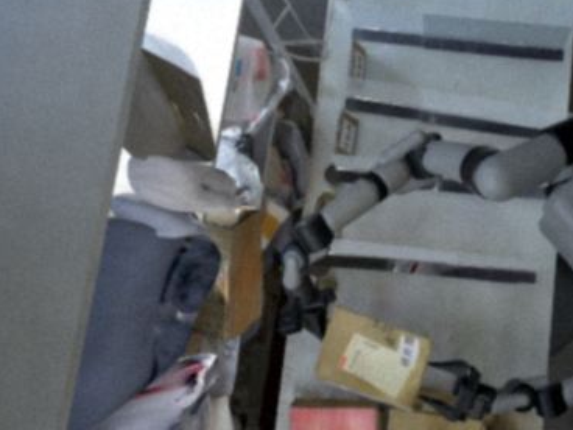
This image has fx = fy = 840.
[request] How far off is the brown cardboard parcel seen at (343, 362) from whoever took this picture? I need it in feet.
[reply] 5.4 ft
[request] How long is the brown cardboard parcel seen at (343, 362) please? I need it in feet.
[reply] 0.7 ft
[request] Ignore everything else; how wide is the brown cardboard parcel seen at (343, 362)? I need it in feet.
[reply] 0.5 ft
